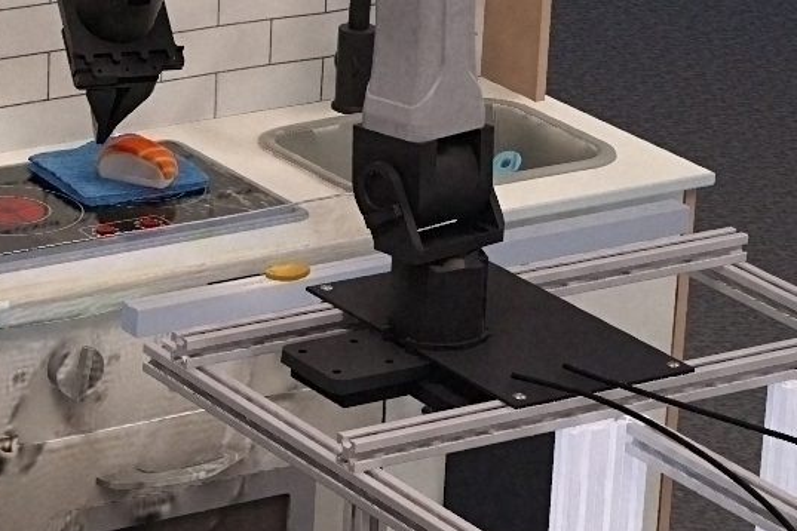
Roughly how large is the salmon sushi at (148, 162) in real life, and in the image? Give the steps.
True size ~ 5.8 cm
Opposite edges: (99, 152), (177, 168)
Size in the image = sqrt((177 - 99)**2 + (168 - 152)**2) = 80 px
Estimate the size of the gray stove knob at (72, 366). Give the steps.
True size ~ 4.0 cm
Opposite edges: (53, 352), (97, 385)
Size in the image = sqrt((97 - 53)**2 + (385 - 352)**2) = 55 px
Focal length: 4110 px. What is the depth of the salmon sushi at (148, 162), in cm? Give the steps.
Distance from the camera = focal length * true size / size in the image = 4110 * 5.8 / 80 = 298.0 cm
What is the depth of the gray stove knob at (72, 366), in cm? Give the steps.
Distance from the camera = focal length * true size / size in the image = 4110 * 4.0 / 55 = 298.9 cm
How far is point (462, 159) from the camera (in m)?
2.622
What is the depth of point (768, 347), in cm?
266.4
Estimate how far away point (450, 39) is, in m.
2.585
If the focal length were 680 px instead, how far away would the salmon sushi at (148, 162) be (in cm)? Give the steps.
Distance from the camera = focal length * true size / size in the image = 680 * 5.8 / 80 = 49.3 cm
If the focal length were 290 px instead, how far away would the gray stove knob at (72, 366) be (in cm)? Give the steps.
Distance from the camera = focal length * true size / size in the image = 290 * 4.0 / 55 = 21.1 cm
